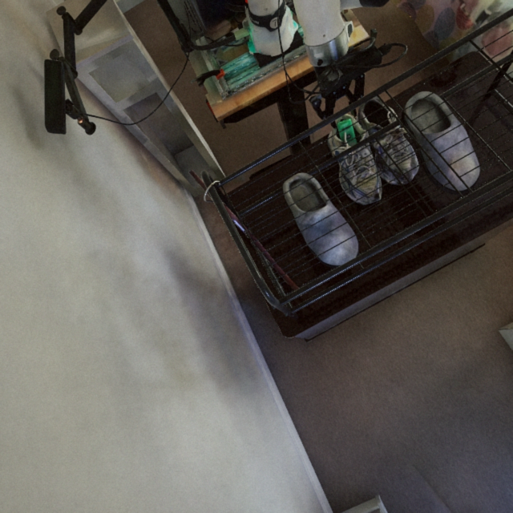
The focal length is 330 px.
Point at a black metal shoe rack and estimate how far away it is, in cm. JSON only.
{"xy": [233, 232], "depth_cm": 57.0}
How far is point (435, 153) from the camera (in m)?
0.741
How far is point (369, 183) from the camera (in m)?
0.913
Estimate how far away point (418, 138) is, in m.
0.769
